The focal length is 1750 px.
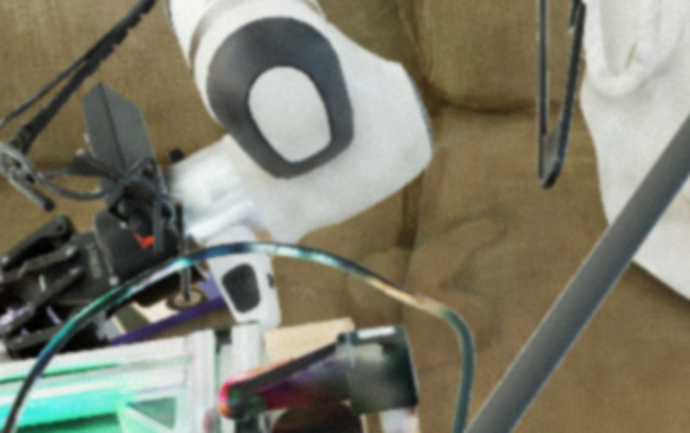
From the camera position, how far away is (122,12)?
1524mm

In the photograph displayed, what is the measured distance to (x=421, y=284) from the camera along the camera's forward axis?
140.1cm

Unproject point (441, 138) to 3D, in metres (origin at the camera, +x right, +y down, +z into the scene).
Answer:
(0.087, -0.070, 1.576)

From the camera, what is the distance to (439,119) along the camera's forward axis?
160.4 cm

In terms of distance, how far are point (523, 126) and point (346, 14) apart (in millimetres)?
186

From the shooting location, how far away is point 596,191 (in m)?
1.451

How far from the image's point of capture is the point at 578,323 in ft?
1.939

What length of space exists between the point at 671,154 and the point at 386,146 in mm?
577

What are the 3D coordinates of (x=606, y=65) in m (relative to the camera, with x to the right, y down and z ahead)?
(0.193, -0.111, 1.286)

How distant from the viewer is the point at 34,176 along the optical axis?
1.048 meters

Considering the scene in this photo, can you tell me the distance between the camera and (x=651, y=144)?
1.254 m

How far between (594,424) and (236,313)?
10.72 inches

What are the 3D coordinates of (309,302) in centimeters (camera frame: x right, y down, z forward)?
(-2.8, 6.9, 140.4)

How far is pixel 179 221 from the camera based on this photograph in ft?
3.682

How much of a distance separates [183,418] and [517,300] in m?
0.500

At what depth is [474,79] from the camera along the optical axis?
1.582 m
